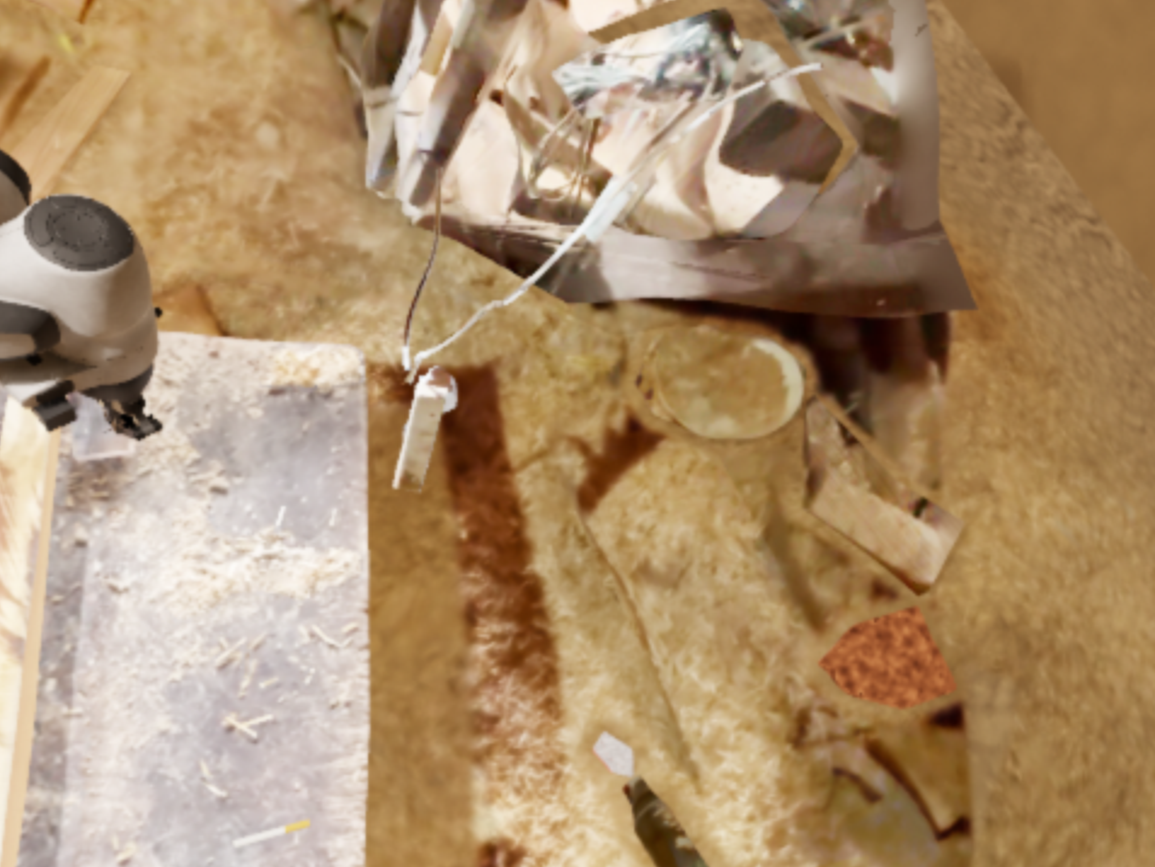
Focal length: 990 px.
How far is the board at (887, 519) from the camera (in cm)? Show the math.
Actual span ≈ 27.0 cm
Edges: (801, 446), (941, 565)
Span in the image = √((941 − 801)² + (565 − 446)²) = 184 px
Depth = focal length × actual span ÷ span in the image = 990 × 27.0 ÷ 184 = 145.3 cm
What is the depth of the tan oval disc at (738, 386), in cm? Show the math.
Actual span ≈ 24.8 cm
Edges: (641, 366), (801, 400)
Span in the image = √((801 − 641)² + (400 − 366)²) = 164 px
Depth = focal length × actual span ÷ span in the image = 990 × 24.8 ÷ 164 = 149.7 cm
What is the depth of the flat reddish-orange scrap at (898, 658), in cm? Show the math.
Actual span ≈ 15.4 cm
Edges: (835, 683), (936, 645)
Span in the image = √((936 − 835)² + (683 − 645)²) = 108 px
Depth = focal length × actual span ÷ span in the image = 990 × 15.4 ÷ 108 = 141.2 cm
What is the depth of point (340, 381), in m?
1.243
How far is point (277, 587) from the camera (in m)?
1.122
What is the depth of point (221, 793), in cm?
102.4
